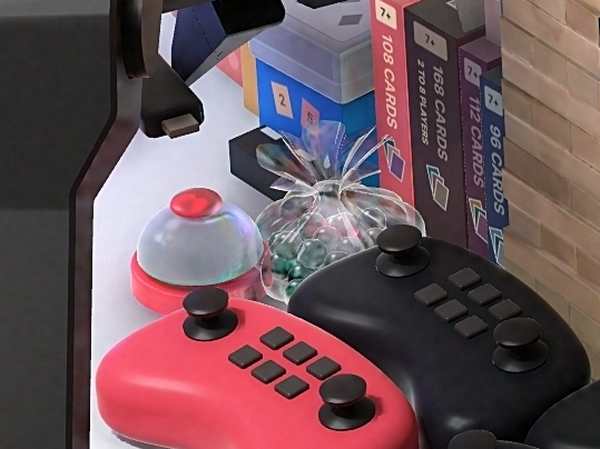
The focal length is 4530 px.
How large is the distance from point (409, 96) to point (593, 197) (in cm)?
15.2

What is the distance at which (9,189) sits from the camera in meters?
1.547

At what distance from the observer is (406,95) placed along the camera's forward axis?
2.034 meters

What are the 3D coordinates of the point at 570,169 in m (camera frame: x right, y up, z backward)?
(0.114, 0.023, -1.917)

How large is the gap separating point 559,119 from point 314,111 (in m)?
0.193

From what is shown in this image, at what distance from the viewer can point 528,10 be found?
190.8cm

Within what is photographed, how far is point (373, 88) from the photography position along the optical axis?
6.747 ft

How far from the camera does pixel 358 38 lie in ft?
6.702

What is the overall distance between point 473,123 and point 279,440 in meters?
0.206

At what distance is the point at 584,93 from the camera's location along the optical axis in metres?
1.886

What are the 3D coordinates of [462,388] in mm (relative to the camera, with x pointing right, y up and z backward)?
(68, -68, -1886)

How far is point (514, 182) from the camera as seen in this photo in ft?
6.426

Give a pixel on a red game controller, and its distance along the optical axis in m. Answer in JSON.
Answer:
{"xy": [209, 359], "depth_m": 1.915}

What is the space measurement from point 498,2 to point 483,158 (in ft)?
0.231

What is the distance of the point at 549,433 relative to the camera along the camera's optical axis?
1.855m
